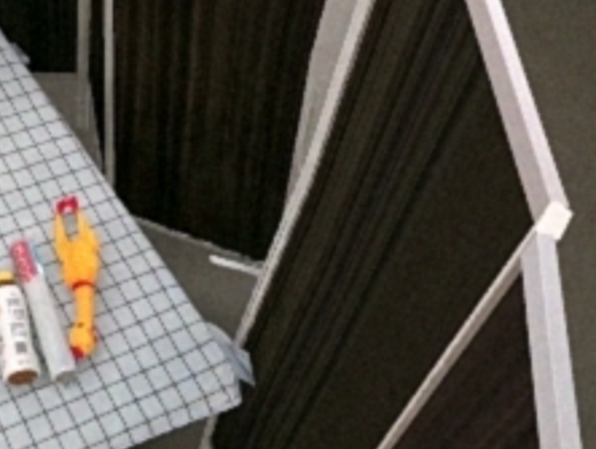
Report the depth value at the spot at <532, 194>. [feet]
2.4 ft
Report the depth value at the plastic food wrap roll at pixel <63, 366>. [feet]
5.2 ft
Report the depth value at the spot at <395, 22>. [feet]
3.5 ft
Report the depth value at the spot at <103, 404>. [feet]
5.3 ft
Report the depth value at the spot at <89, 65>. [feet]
8.8 ft
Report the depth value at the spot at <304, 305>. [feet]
4.7 ft
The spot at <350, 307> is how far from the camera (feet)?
4.0 ft
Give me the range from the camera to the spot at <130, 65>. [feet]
6.6 ft
